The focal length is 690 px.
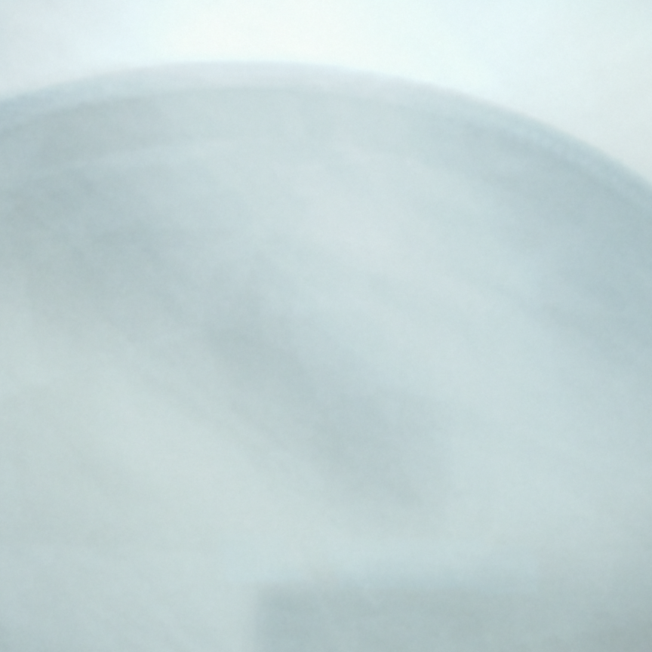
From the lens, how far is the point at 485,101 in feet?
0.270

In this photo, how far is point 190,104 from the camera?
0.083 meters

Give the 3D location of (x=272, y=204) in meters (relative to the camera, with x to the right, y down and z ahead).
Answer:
(-0.007, -0.015, 0.087)

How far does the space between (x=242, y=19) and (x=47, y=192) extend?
3.3cm

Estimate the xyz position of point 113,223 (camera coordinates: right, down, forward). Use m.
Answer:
(-0.027, -0.013, 0.089)

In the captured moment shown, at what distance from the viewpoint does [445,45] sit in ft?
0.253

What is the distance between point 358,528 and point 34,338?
5.5 cm

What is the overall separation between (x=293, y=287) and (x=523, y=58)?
3.9 centimetres

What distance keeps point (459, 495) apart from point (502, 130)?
0.053 metres

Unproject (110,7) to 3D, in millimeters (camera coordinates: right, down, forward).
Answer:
(-23, -34, 74)

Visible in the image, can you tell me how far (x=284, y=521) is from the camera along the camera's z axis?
0.106 meters

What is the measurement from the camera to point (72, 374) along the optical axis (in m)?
0.097

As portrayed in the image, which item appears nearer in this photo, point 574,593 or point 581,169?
point 581,169

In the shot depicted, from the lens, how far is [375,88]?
0.270ft

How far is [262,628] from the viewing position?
4.52 inches

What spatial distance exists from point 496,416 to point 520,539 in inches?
0.90

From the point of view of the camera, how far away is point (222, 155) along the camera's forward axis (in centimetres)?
8.5

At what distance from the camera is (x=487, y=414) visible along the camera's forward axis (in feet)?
0.324

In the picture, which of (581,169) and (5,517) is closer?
(581,169)

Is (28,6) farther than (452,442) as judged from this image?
No

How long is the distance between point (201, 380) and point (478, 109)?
2.00 inches
